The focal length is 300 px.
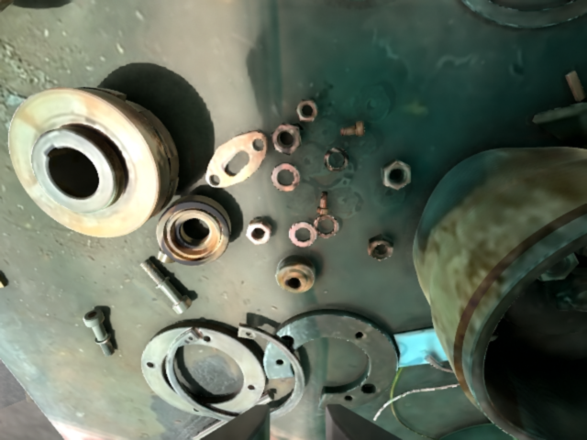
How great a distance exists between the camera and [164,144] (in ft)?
0.41

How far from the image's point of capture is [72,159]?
12.4cm

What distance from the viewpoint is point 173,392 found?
206 millimetres

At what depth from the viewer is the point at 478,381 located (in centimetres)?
8.9

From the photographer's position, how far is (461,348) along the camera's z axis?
9.1 cm

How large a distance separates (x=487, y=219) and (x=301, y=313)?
0.377 ft

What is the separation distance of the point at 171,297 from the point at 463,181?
156 millimetres

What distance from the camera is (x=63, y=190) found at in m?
0.12

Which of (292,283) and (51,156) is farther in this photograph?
(292,283)

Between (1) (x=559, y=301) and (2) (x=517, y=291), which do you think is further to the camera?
(1) (x=559, y=301)

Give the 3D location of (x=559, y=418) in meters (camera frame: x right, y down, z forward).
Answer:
(0.093, 0.069, 0.107)

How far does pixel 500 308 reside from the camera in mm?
78

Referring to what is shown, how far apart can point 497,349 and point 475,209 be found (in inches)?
2.58

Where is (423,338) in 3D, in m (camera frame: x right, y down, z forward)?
(0.075, 0.069, 0.177)

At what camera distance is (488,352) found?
12.6 cm

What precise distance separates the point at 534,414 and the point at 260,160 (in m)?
0.14

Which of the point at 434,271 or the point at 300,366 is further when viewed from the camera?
the point at 300,366
